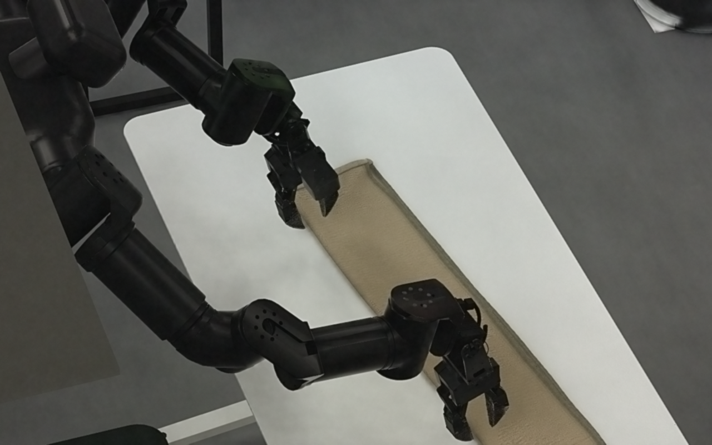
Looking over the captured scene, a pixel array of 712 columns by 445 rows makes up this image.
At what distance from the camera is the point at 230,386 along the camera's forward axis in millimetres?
5376

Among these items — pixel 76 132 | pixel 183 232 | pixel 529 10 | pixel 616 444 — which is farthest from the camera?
pixel 529 10

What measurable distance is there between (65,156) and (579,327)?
1.028 meters

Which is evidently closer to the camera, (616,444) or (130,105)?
(616,444)

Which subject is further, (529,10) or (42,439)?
(529,10)

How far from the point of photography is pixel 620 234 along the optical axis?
5.704 meters

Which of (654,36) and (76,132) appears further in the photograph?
(654,36)

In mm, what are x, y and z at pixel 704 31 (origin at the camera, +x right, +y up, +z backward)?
(775, 425, -6175)

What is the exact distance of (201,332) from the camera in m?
3.730

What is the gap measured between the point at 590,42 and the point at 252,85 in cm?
209.5

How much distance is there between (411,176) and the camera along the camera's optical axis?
4.645 meters

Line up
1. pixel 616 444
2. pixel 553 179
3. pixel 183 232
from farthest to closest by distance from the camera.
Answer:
pixel 553 179 > pixel 183 232 > pixel 616 444

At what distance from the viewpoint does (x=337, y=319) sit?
14.447 ft

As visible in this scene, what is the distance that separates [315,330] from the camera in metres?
3.835

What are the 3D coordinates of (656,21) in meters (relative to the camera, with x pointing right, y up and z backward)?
(0.671, 0.448, -6.209)

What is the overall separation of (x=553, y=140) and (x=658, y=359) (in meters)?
0.668

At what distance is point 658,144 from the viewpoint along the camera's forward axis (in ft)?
19.386

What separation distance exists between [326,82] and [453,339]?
1.006 m

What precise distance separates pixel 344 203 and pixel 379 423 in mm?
484

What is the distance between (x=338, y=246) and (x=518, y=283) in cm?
30.1

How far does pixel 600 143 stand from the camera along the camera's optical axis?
19.390 ft

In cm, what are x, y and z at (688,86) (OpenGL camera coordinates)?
(72.4, 29.6, -605.0)

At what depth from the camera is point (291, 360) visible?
3.741 metres
